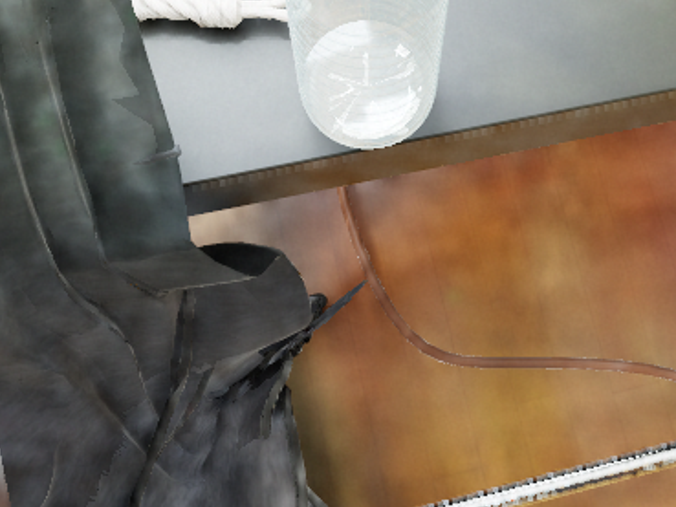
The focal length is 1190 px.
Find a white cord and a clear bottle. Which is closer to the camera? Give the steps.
White cord: pixel (206, 11), depth ≈ 53.6 cm
Clear bottle: pixel (381, 44), depth ≈ 41.5 cm
Depths: 41.5 < 53.6
Closer to the camera: clear bottle
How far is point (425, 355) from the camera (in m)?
0.96
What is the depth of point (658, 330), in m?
0.97
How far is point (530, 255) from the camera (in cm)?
98.9
